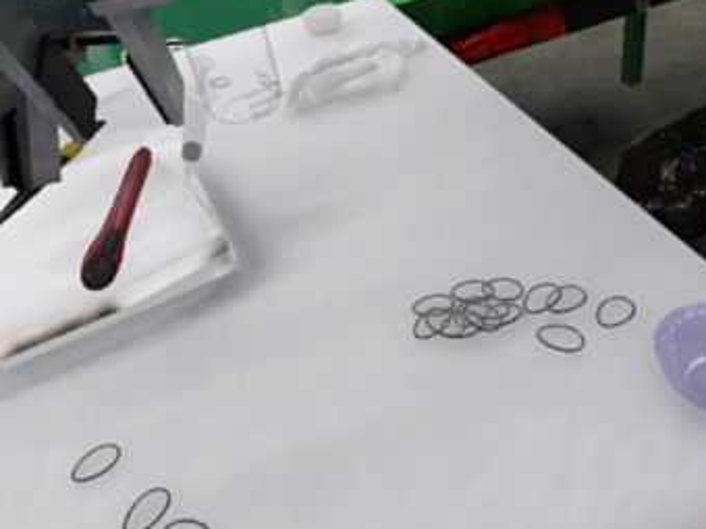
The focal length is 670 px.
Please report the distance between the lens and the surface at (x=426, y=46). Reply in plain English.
That's 56 cm.
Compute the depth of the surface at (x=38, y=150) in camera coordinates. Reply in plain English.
The surface at (x=38, y=150) sits about 38 cm away.
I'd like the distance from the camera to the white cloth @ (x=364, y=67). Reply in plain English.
Its depth is about 52 cm.
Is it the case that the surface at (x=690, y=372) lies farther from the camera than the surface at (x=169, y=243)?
no
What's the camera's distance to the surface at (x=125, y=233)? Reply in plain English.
37 cm from the camera.
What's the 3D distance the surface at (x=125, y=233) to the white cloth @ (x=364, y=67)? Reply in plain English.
The distance is about 24 cm.
